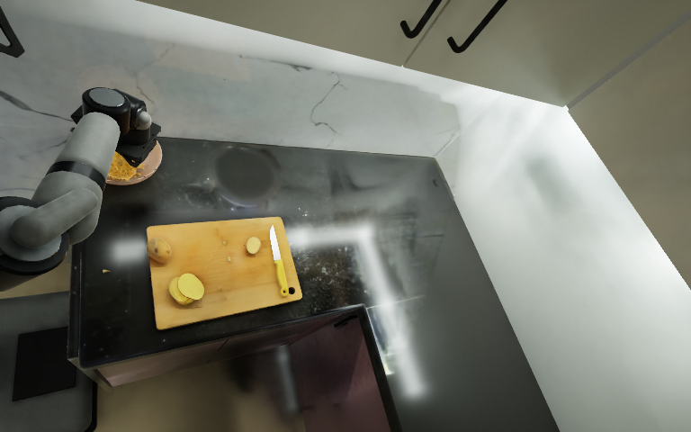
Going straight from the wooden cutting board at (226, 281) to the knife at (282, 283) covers 13.3 centimetres.
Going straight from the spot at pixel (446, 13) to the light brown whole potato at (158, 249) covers 69.5 centimetres.
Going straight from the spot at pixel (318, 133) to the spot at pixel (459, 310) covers 72.8 centimetres.
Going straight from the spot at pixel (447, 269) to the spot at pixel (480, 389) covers 36.8 centimetres.
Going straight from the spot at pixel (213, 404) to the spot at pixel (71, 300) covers 93.8 centimetres.
